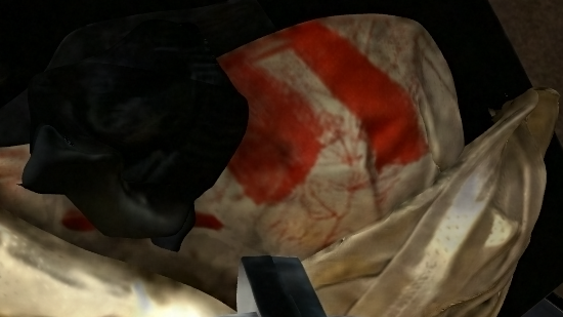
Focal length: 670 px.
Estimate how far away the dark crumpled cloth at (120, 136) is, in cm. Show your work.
Physical span ≈ 8.5 cm
Edges: (79, 210), (185, 22)
Span in pixels = √((185 - 79)² + (210 - 22)²) = 216 px
Depth = focal length · physical span / span in pixels = 670 · 8.5 / 216 = 26.4 cm
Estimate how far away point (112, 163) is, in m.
0.233
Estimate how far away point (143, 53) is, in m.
0.250
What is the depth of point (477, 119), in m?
0.387
